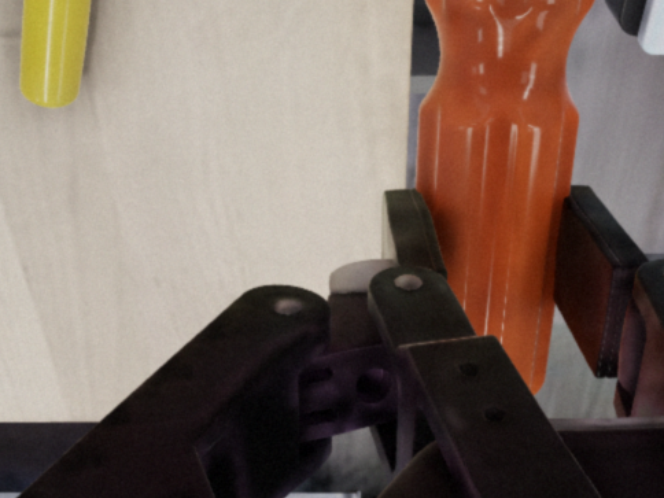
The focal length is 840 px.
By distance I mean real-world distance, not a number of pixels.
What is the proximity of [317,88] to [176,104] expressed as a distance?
0.049m

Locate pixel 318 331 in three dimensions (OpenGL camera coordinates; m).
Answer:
(-0.002, -0.012, -0.118)

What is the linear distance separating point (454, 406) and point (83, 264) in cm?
26.4

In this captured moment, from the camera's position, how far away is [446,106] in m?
0.153

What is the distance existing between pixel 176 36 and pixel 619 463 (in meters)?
0.218

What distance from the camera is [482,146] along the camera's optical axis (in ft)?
0.491

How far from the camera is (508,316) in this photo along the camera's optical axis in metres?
0.161

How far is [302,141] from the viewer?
29.7cm

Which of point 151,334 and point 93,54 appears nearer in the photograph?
point 93,54

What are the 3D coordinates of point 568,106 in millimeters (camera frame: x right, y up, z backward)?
(43, 26, -154)

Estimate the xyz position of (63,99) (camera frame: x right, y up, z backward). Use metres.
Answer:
(-0.086, 0.048, -0.268)

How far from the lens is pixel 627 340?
0.133 metres

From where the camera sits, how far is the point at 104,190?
0.310m

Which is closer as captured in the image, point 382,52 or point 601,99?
point 382,52

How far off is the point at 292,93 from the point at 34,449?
1661 millimetres

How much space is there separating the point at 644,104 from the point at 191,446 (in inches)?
49.91

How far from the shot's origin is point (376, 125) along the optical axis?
0.293 metres

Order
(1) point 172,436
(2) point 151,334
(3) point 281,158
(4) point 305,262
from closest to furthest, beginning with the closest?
(1) point 172,436, (3) point 281,158, (4) point 305,262, (2) point 151,334

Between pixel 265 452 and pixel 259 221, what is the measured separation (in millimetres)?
210

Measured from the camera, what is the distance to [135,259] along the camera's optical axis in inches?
13.03

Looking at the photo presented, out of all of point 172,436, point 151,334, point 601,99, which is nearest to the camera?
point 172,436

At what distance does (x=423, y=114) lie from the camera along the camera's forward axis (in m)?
0.159

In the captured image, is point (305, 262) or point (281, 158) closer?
point (281, 158)
